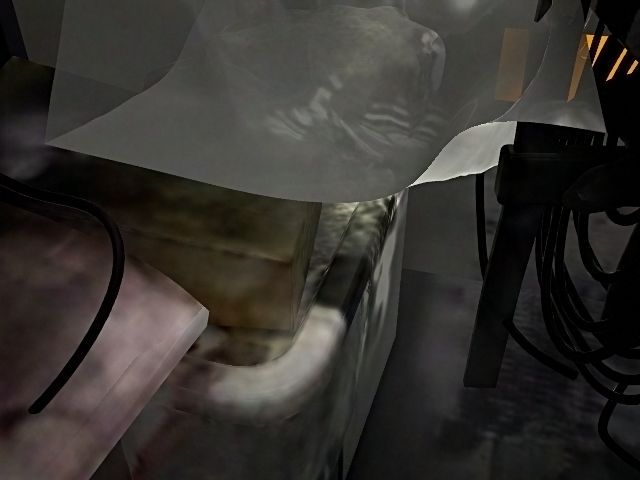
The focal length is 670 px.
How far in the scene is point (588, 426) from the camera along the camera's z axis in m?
1.001

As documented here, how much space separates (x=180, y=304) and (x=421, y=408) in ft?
2.534

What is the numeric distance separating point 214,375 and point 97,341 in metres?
0.117

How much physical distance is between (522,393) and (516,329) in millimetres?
756

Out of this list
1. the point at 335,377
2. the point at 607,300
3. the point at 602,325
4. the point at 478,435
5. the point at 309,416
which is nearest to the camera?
the point at 602,325

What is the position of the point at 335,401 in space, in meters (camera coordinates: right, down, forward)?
(0.013, 0.139, 0.575)

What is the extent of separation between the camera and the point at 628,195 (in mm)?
248

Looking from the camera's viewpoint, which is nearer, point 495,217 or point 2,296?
point 2,296

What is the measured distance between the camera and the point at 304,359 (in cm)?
40.9

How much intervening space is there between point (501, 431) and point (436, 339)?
0.203 metres

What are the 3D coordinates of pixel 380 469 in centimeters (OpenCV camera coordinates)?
(8.5, 32.4, 94.4)

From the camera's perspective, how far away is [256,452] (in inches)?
17.34

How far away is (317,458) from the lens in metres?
0.545

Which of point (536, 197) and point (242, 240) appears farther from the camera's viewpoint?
point (242, 240)

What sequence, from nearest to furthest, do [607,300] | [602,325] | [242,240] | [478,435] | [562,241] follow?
[602,325] → [607,300] → [562,241] → [242,240] → [478,435]

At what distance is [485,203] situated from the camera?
1.482 m

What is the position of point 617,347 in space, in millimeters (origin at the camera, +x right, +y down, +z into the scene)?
(132, 48, 296)

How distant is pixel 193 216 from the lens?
1.385 ft

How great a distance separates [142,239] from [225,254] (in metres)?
0.051

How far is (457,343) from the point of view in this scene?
114.0cm

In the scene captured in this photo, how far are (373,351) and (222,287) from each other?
0.560 m

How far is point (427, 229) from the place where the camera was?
1405 millimetres

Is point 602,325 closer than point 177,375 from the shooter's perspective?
Yes
